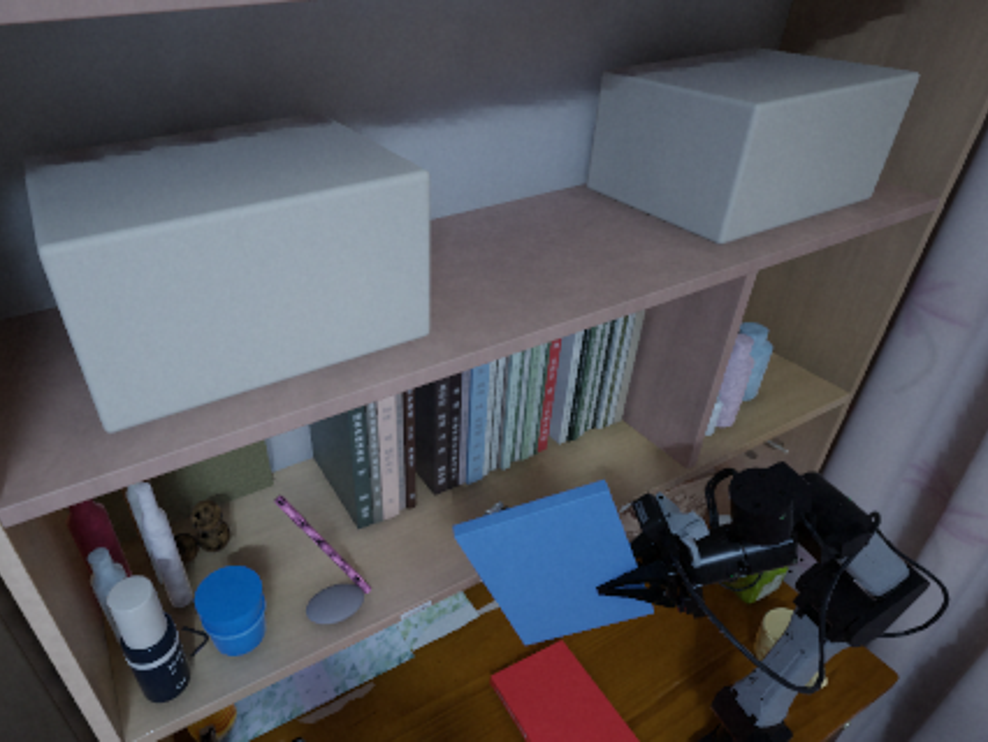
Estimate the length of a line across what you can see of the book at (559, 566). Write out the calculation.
Physical span ≈ 16.1 cm
Opposite edges: (489, 588), (630, 545)
Span in pixels = sqrt((630 - 489)^2 + (588 - 545)^2) = 147 px
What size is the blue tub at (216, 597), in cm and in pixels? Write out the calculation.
Physical span ≈ 9.6 cm
Opposite edges: (230, 565), (230, 656)
Span in pixels = 656 - 565 = 91 px
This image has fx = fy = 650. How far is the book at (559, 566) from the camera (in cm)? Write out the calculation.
Distance = focal length * physical span / span in pixels = 650 * 16.1 / 147 = 71.2 cm
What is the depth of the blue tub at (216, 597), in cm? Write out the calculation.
Distance = focal length * physical span / span in pixels = 650 * 9.6 / 91 = 68.6 cm
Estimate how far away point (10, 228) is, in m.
0.640
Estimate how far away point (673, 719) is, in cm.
111.3
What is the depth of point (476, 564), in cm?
69.5
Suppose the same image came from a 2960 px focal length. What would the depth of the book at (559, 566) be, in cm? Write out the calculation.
Distance = focal length * physical span / span in pixels = 2960 * 16.1 / 147 = 324.2 cm
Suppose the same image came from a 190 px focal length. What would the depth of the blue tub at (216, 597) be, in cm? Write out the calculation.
Distance = focal length * physical span / span in pixels = 190 * 9.6 / 91 = 20.0 cm
